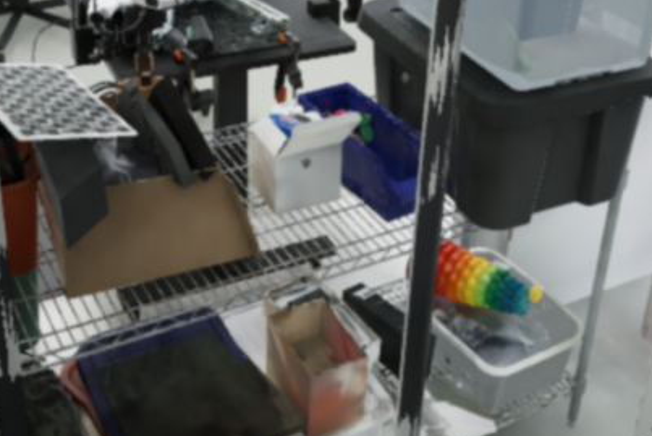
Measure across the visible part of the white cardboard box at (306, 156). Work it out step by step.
Physical size: about 18.6 cm
Edge pixels: (305, 112), (308, 207)
Apparent size = sqrt((308 - 305)^2 + (207 - 112)^2) = 95 px
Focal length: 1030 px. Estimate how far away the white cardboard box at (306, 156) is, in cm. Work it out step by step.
Distance from the camera = focal length * physical size / apparent size = 1030 * 18.6 / 95 = 201.7 cm
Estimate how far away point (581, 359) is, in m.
2.451
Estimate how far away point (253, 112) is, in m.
3.826
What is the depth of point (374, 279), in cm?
300.1
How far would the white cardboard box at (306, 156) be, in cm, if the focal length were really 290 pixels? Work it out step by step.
Distance from the camera = focal length * physical size / apparent size = 290 * 18.6 / 95 = 56.8 cm
